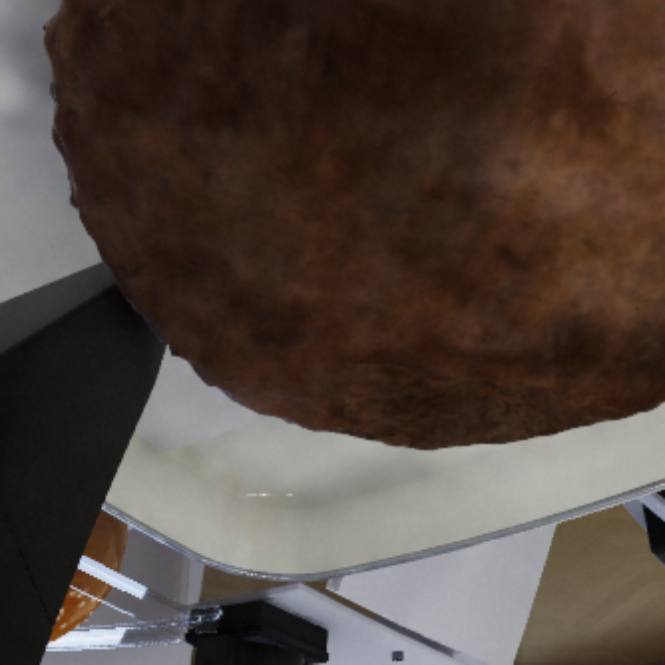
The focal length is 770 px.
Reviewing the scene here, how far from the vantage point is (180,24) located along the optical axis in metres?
0.068

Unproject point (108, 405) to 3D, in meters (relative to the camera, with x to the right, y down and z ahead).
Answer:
(-0.029, 0.010, 0.096)

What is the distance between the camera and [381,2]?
0.209ft

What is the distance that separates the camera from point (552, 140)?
7.2 centimetres

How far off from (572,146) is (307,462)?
163mm

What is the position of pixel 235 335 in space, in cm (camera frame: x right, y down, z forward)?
(-1.2, 0.1, 9.7)

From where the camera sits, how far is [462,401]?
10.0cm

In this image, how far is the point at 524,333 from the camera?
90 millimetres

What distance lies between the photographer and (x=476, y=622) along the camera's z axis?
20.81 inches

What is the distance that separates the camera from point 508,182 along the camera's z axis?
7.5 centimetres

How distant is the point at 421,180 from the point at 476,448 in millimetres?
140

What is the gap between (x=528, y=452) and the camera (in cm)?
19.6

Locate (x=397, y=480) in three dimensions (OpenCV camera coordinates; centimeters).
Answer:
(1.8, 4.3, 21.8)

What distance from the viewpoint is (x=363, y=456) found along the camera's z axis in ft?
0.709
